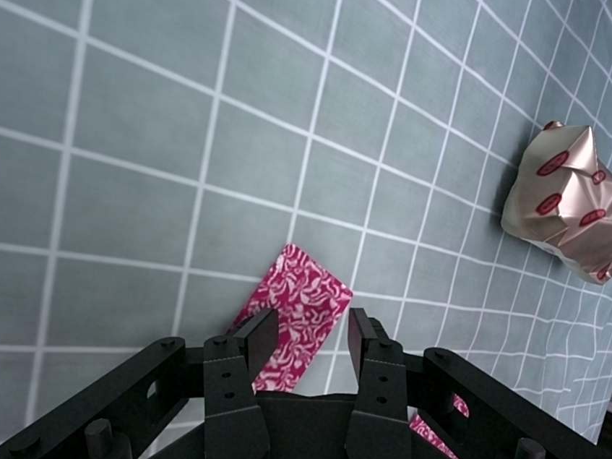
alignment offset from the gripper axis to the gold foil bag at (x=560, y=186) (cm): right: 17, up: 7
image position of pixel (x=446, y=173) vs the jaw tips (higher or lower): higher
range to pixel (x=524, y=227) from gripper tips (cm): 18
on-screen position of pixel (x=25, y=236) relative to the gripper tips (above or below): above
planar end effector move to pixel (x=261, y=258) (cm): left: 3, up: 4
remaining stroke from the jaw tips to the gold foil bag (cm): 8
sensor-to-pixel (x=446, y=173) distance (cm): 20
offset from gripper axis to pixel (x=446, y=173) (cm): right: 9, up: 8
